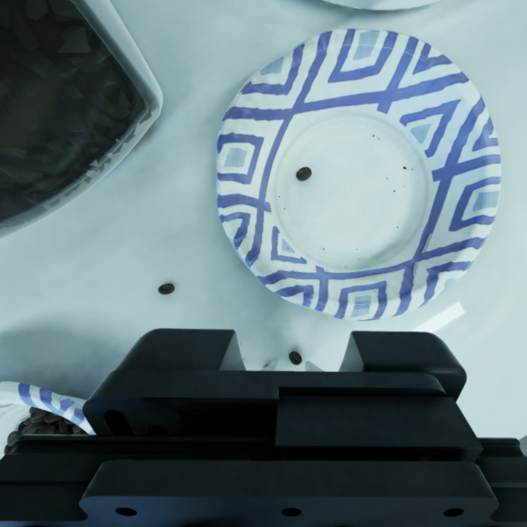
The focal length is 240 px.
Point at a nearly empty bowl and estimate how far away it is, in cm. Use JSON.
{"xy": [400, 248], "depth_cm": 15.8}
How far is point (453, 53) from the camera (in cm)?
15.8
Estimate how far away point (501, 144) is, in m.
0.16
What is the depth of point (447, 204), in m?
0.14
